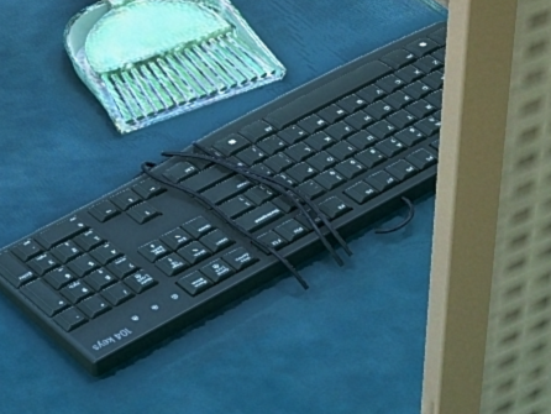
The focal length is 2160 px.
The range from the camera to the black keyboard located at x=131, y=291 is 143 cm.
Of the surface at x=90, y=292 and the mint green dustpan located at x=169, y=57, the one sitting further away is the mint green dustpan located at x=169, y=57.
The estimated depth of the surface at x=93, y=52 from the camera is 164 cm.
